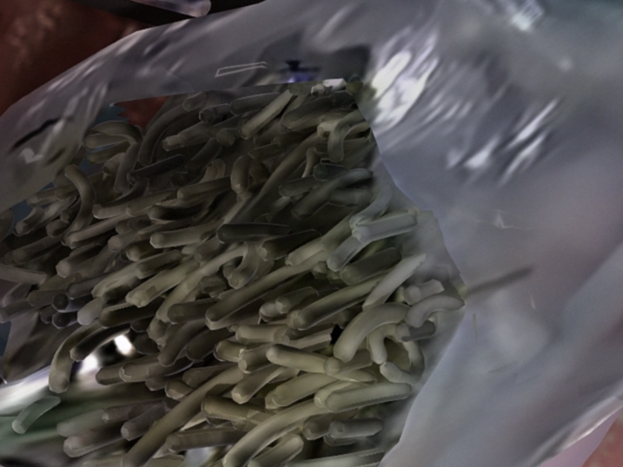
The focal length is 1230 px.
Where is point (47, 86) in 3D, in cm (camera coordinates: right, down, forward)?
(-8.0, -4.5, 37.3)

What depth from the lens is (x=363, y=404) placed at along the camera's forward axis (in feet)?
0.845

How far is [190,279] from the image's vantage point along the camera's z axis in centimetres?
29.0

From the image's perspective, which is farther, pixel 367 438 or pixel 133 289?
pixel 133 289

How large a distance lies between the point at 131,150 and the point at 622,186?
15.3 centimetres

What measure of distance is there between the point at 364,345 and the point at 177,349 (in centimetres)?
4.4

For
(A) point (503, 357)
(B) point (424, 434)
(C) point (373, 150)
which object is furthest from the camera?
(C) point (373, 150)

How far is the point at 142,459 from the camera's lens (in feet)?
0.807

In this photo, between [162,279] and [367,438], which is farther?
[162,279]

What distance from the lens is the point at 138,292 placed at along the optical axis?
0.914ft

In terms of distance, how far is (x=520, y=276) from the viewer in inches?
11.43

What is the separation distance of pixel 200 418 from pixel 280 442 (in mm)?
19

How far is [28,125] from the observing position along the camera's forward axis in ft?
1.184

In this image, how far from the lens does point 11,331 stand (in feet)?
1.090

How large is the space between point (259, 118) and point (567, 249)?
109 mm

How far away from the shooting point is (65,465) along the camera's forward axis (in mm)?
260

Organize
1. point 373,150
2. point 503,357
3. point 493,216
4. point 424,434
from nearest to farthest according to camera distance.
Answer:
point 424,434 → point 503,357 → point 493,216 → point 373,150

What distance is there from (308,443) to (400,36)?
0.482ft

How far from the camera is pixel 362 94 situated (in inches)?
13.42

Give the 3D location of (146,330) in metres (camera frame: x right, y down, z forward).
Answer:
(-0.039, 0.023, 0.293)

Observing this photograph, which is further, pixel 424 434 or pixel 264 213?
pixel 264 213

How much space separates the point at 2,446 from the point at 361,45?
165mm

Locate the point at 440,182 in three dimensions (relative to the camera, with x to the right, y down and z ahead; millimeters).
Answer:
(32, -13, 307)
